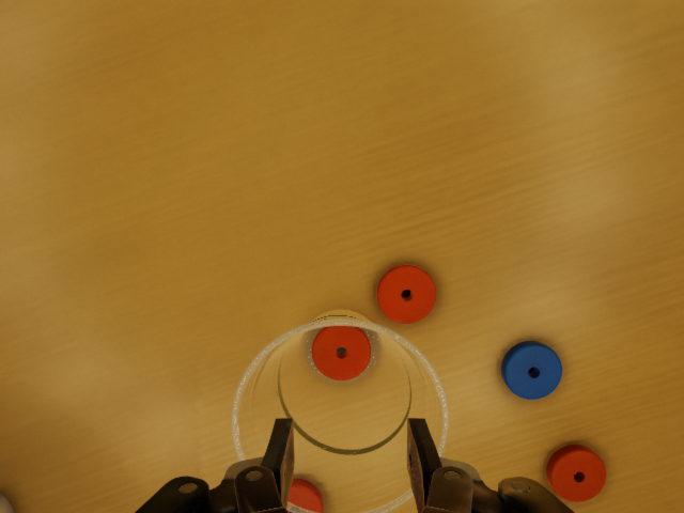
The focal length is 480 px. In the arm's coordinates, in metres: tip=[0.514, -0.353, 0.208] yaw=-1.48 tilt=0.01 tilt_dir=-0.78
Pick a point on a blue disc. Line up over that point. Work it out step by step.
Blue disc: at (510, 370)
Going straight down, the gripper lands at: (346, 349)
Gap right in the image ≈ 0.106 m
Gap up in the image ≈ -0.016 m
Image right, in the arm's axes = (cos(yaw), sin(yaw)) = (cos(-1.48), sin(-1.48)) = (0.091, -0.996)
Image up, in the arm's axes = (-sin(yaw), cos(yaw)) = (0.996, 0.091)
Move = gap right × image right + gap up × image up = 0.106 × (0.091, -0.996) + (-0.016) × (0.996, 0.091) = (-0.006, -0.107) m
New position = tip + move = (0.514, -0.353) + (-0.006, -0.107) = (0.508, -0.460) m
Distance to move = √((-0.006)² + (-0.107)²) = 0.107 m
Already lined up (within 0.02 m)? 0.107 ≥ 0.02, so no
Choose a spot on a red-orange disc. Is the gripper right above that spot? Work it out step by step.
Red-orange disc: at (399, 276)
Going straight down, the gripper lands at: (346, 349)
Gap right in the image ≈ 0.033 m
Gap up in the image ≈ 0.047 m
Image right, in the arm's axes = (cos(yaw), sin(yaw)) = (cos(-1.48), sin(-1.48)) = (0.091, -0.996)
Image up, in the arm's axes = (-sin(yaw), cos(yaw)) = (0.996, 0.091)
Move = gap right × image right + gap up × image up = 0.033 × (0.091, -0.996) + 0.047 × (0.996, 0.091) = (0.050, -0.029) m
New position = tip + move = (0.514, -0.353) + (0.050, -0.029) = (0.564, -0.382) m
Distance to move = √(0.050² + (-0.029)²) = 0.058 m
Lined up (within 0.02 m)? 0.058 ≥ 0.02, so no
